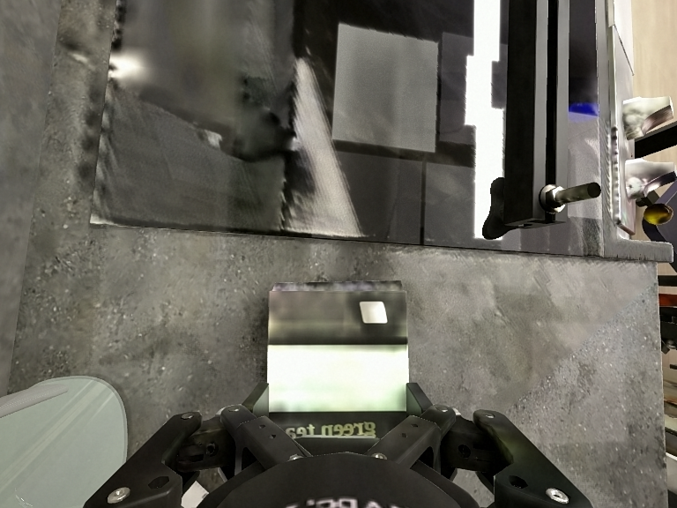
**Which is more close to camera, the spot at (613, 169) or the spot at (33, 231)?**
The spot at (33, 231).

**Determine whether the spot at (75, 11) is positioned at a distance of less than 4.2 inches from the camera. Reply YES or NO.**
NO.

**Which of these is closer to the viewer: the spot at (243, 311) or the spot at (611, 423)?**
The spot at (243, 311).

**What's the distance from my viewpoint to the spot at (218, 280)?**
10.2 inches.

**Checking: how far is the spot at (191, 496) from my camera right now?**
9.5 inches.

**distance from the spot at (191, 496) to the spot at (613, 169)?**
21.1 inches.

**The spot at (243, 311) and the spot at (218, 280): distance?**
1.4 inches.

